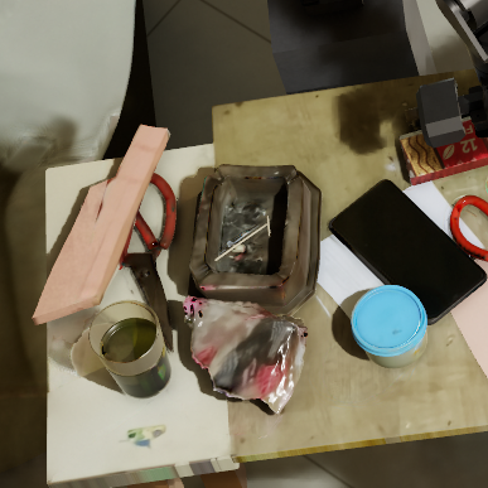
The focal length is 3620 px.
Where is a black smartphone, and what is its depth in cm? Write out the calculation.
Position in the image: (386, 251)
Endpoints: (379, 280), (435, 223)
Span in pixels = sqrt((435 - 379)**2 + (280 - 223)**2) = 80 px
Actual span ~ 8.1 cm
Depth = focal length * actual span / span in pixels = 3620 * 8.1 / 80 = 366.5 cm
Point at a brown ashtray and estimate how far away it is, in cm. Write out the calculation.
Position in the image: (266, 273)
Endpoints: (192, 230), (320, 245)
Span in pixels = sqrt((320 - 192)**2 + (245 - 230)**2) = 129 px
Actual span ~ 12.7 cm
Depth = focal length * actual span / span in pixels = 3620 * 12.7 / 129 = 356.4 cm
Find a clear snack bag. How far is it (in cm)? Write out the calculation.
Position in the image: (257, 348)
Endpoints: (191, 332), (301, 369)
Span in pixels = sqrt((301 - 191)**2 + (369 - 332)**2) = 116 px
Actual span ~ 11.7 cm
Depth = focal length * actual span / span in pixels = 3620 * 11.7 / 116 = 365.1 cm
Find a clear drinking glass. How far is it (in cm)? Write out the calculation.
Position in the image: (136, 363)
Endpoints: (104, 364), (162, 335)
Span in pixels = sqrt((162 - 104)**2 + (364 - 335)**2) = 65 px
Actual span ~ 6.3 cm
Depth = focal length * actual span / span in pixels = 3620 * 6.3 / 65 = 350.9 cm
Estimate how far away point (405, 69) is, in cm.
376.9
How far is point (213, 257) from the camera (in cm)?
356.7
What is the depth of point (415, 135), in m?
3.618
